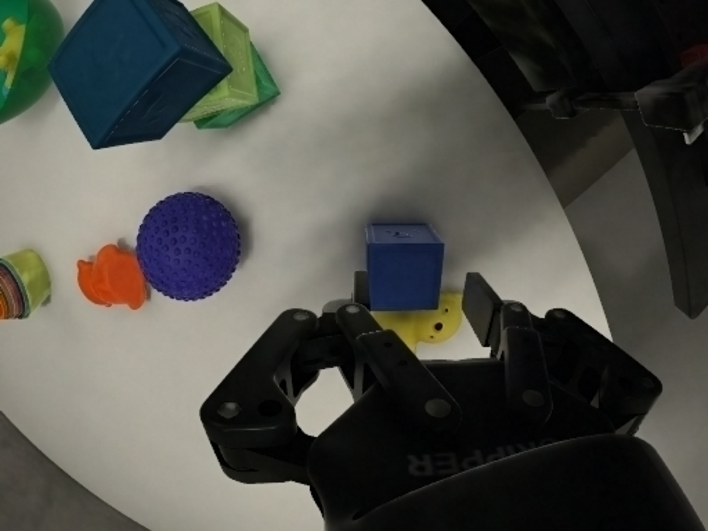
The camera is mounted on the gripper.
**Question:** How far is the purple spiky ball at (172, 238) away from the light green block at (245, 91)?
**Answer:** 105 millimeters

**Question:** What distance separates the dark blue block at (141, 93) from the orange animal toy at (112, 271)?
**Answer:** 232 millimeters

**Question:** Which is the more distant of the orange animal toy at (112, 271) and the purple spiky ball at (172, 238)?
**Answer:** the orange animal toy

